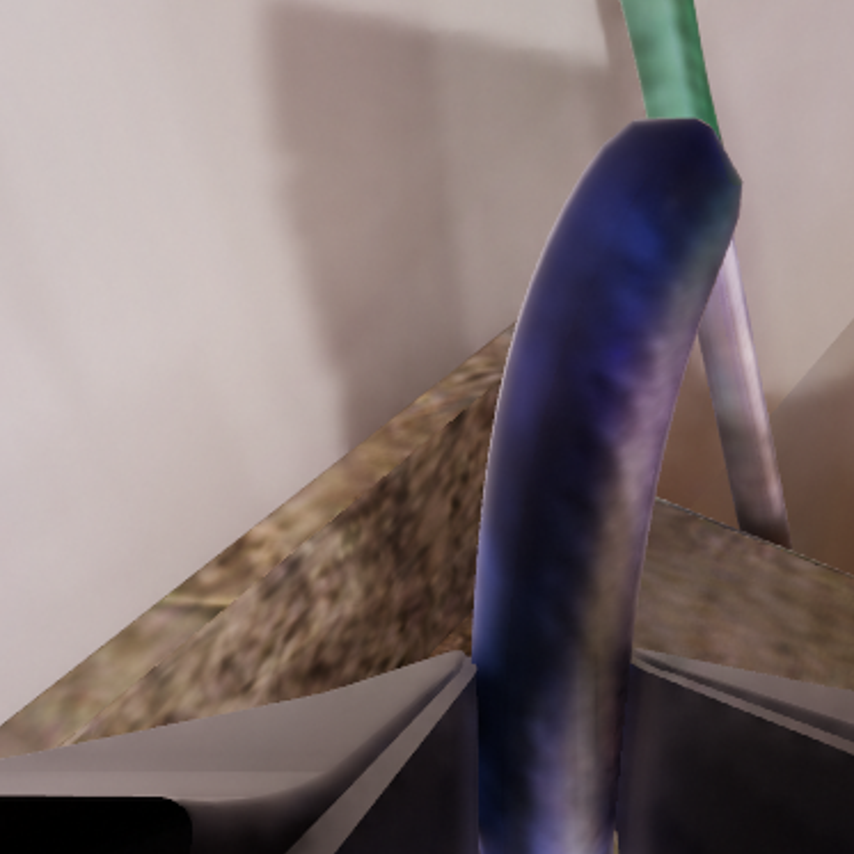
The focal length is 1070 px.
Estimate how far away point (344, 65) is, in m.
0.274
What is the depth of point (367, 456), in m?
0.314
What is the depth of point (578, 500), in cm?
6.4
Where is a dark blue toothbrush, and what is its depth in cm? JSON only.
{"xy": [582, 514], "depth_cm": 6.5}
